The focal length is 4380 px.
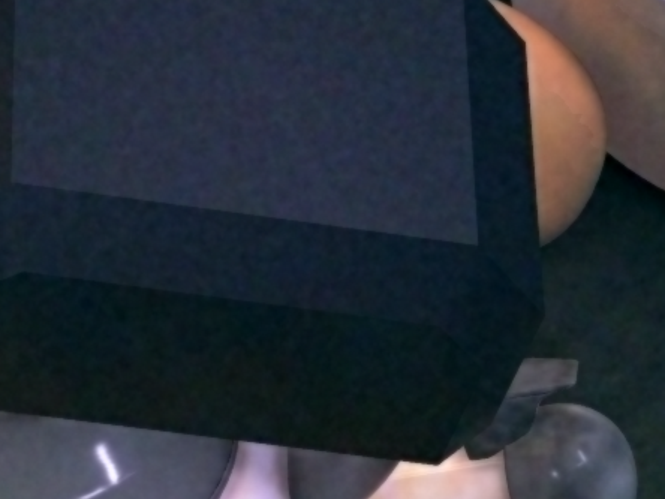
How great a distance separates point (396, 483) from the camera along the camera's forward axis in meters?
0.584

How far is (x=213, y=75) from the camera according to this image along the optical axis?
0.405 metres

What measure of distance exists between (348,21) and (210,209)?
0.092 ft

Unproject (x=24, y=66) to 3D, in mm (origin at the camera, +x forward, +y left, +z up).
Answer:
(400, 28, 17)

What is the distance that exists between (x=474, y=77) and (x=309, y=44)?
0.016 m

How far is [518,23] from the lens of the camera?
0.701 meters

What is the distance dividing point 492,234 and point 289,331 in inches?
0.82

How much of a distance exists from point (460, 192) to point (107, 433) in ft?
0.535

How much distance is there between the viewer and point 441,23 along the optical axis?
1.365 ft

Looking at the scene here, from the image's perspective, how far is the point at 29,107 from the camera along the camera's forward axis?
39.7 centimetres

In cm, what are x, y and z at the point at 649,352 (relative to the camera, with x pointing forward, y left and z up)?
(71.3, -5.1, -1.7)

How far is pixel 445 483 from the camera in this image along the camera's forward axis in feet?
1.909

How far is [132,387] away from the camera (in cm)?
40.7

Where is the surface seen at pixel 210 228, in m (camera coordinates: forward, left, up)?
(0.396, 0.011, 0.002)

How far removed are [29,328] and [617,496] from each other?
0.635 feet

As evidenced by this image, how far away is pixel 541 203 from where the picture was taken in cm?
69.6

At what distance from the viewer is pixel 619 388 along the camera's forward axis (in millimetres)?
708
